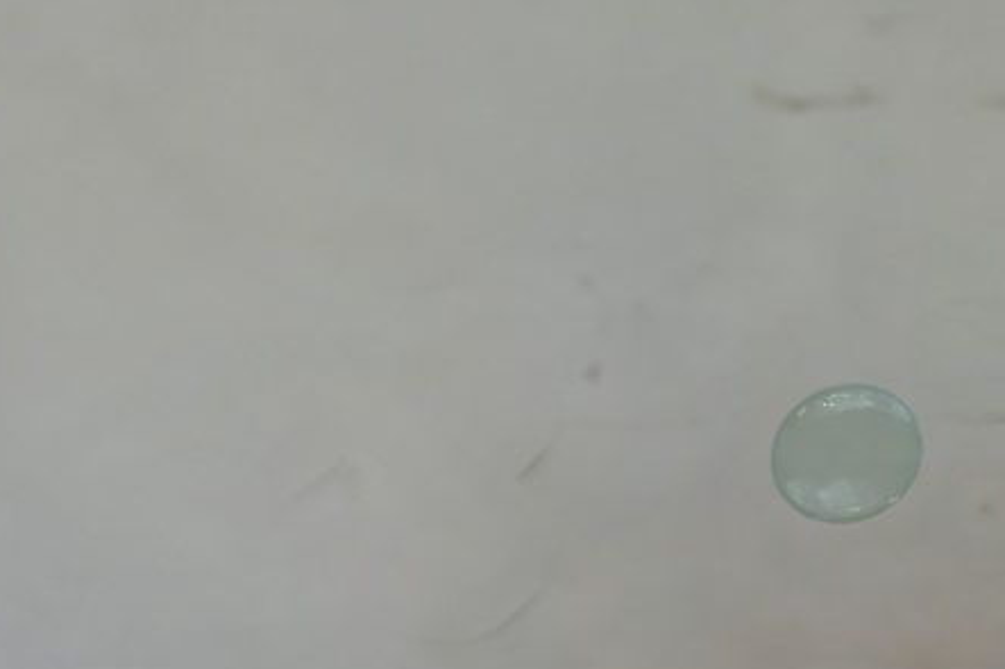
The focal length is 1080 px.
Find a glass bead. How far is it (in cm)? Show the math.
Location: (838, 450)
Edges: (792, 507), (900, 399)
Span in the image = sqrt((900 - 792)**2 + (507 - 399)**2) = 153 px
Real span ~ 1.8 cm
Distance from the camera = focal length * real span / span in the image = 1080 * 1.8 / 153 = 12.7 cm
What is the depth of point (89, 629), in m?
0.15
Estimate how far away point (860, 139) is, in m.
0.12
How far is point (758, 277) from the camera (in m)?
0.13
